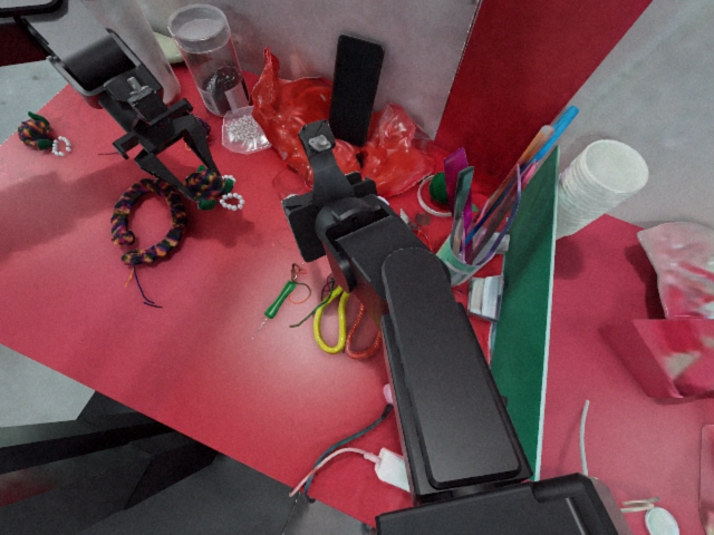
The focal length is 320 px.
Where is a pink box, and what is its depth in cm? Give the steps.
Position in the image: (684, 356)
Edges: (655, 320), (655, 397)
Span in the image = 397 - 320 = 77 px
True span ≈ 11.2 cm
Depth = focal length · true span / span in the image = 320 · 11.2 / 77 = 46.5 cm
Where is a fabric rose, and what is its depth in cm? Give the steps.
Position in the image: (206, 178)
Edges: (213, 171), (213, 208)
Span in the image = 208 - 171 = 37 px
True span ≈ 5.0 cm
Depth = focal length · true span / span in the image = 320 · 5.0 / 37 = 43.2 cm
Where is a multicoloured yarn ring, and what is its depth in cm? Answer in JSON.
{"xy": [121, 234], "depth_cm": 49.6}
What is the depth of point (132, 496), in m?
0.49
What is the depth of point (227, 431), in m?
0.42
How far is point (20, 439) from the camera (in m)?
0.40
